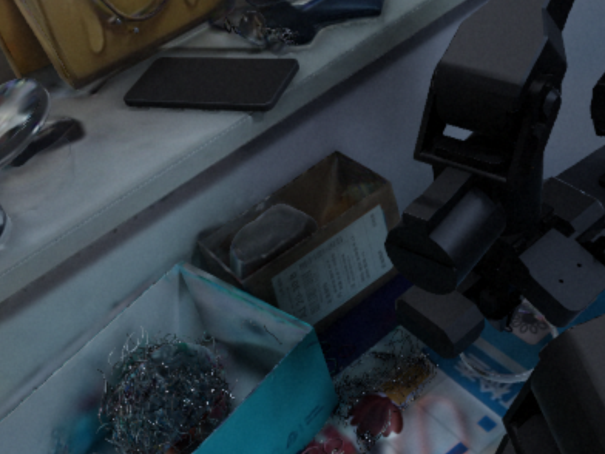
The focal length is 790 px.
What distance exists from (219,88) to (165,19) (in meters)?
0.13

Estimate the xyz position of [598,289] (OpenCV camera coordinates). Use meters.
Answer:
(0.210, 0.045, 0.570)

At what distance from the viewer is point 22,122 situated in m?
0.66

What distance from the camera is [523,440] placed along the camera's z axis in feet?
1.19

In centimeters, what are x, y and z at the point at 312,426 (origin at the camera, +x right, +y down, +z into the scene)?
(0.8, 17.1, 67.7)

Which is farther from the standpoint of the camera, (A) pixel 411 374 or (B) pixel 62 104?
(B) pixel 62 104

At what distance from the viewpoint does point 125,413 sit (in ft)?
2.09

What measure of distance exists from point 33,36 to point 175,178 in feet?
0.95

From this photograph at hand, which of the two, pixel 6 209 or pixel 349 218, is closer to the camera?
pixel 6 209

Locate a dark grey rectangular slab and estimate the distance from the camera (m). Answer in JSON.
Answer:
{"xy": [165, 90], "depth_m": 0.752}

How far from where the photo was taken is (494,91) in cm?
49.3

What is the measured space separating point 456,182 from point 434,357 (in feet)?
0.82

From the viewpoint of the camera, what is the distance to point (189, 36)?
84.6 centimetres

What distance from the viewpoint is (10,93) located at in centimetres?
71.1

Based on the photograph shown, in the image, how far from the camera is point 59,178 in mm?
700

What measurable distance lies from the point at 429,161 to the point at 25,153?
15.05 inches

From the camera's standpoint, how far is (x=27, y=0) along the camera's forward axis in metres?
0.72

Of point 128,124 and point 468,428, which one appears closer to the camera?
point 468,428
